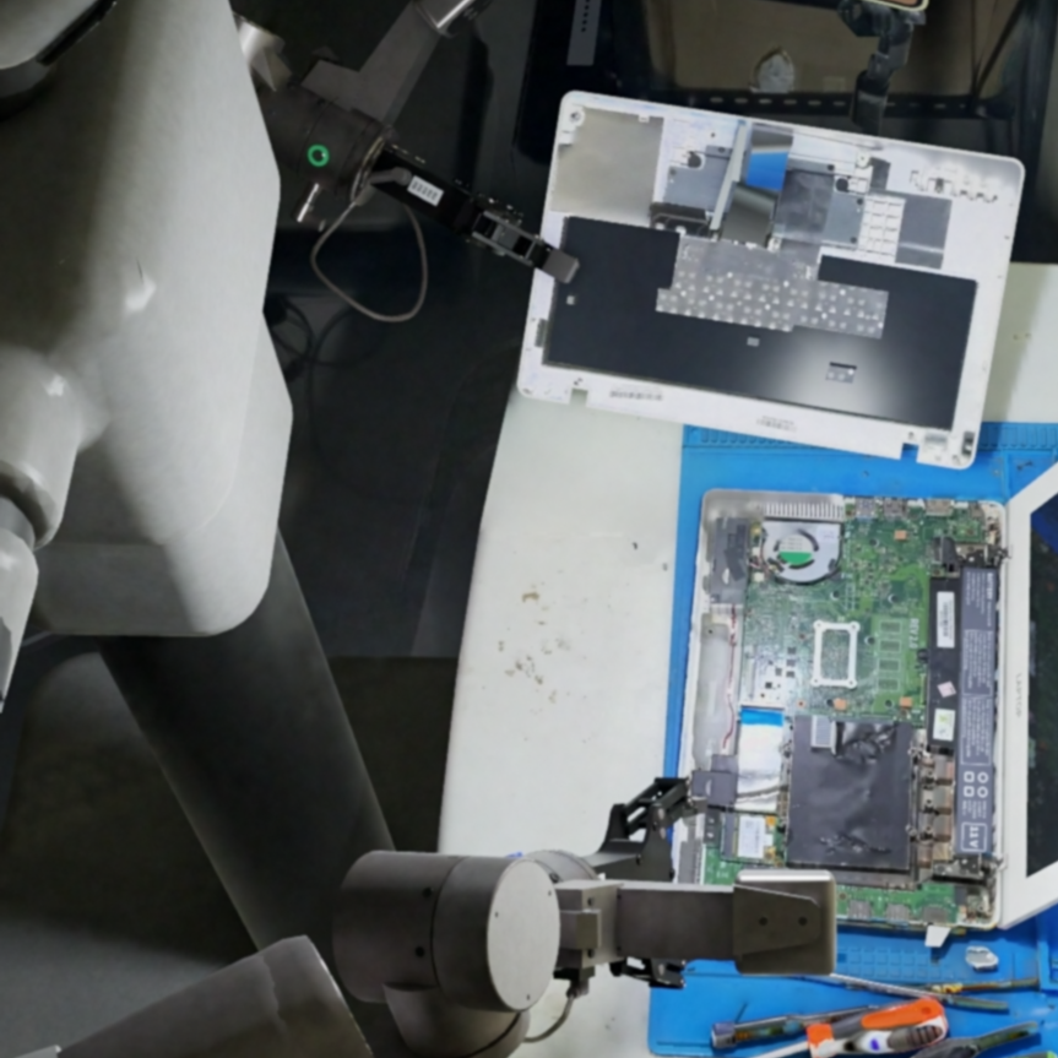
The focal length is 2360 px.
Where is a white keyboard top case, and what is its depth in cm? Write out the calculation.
Location: (846, 276)
Opposite edges: (744, 432), (795, 125)
Apparent size = √((795 − 744)² + (432 − 125)²) = 311 px
Physical size ≈ 20.0 cm
Distance from the camera = focal length × physical size ÷ apparent size = 2360 × 20.0 ÷ 311 = 151.8 cm
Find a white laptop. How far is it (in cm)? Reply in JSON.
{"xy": [1037, 750], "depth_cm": 142.2}
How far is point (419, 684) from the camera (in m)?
1.99
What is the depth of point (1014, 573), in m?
1.51
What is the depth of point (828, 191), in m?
1.51
